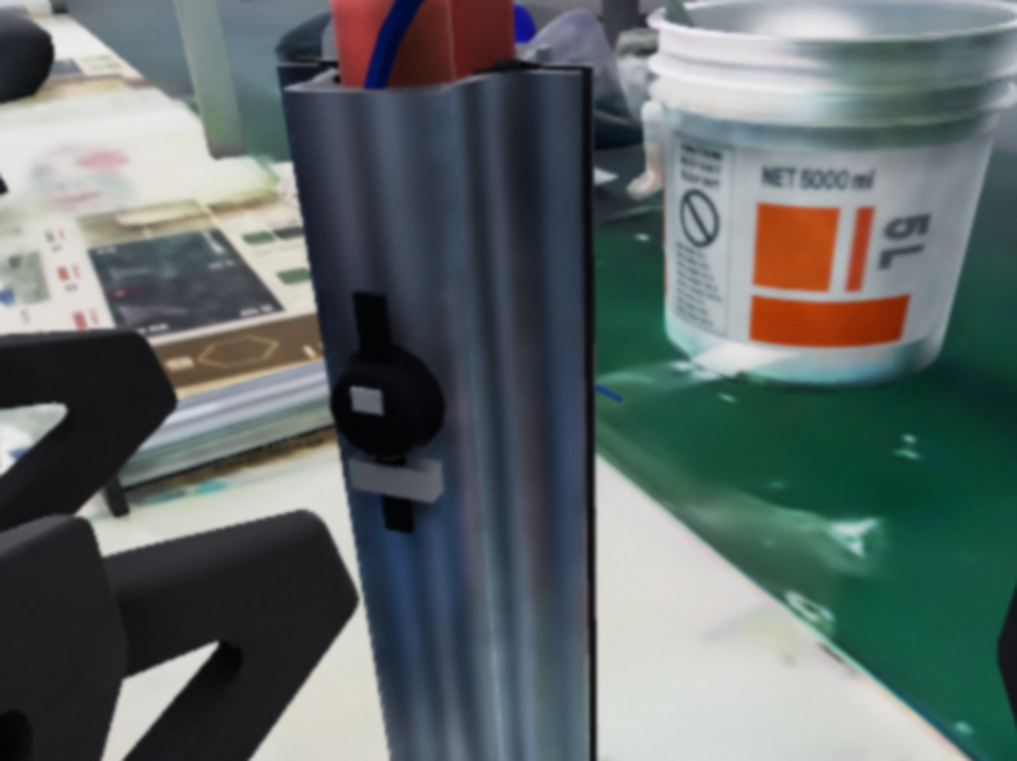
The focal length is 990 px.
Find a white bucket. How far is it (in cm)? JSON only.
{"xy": [900, 106], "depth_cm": 51.0}
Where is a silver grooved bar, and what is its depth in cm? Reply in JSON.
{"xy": [449, 332], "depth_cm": 11.9}
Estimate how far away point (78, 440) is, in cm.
15.2
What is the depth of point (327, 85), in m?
0.112
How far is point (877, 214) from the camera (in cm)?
54.3
